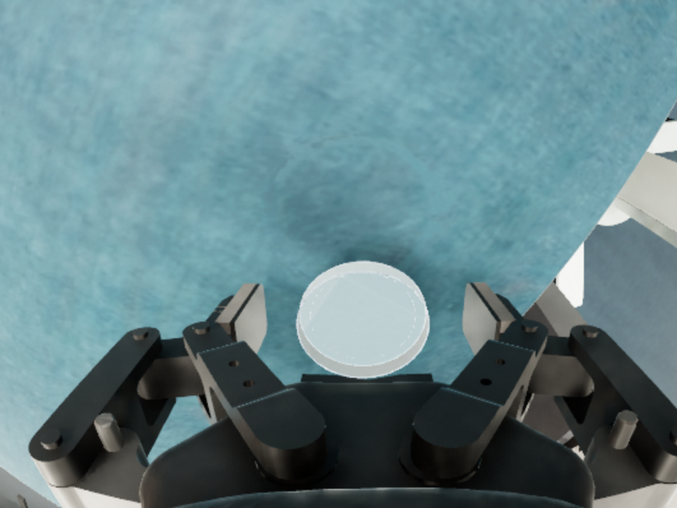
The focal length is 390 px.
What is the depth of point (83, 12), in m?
0.12
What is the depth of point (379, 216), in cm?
16.1
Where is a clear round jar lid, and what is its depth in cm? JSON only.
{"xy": [365, 303], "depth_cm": 17.7}
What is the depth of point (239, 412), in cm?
6.2
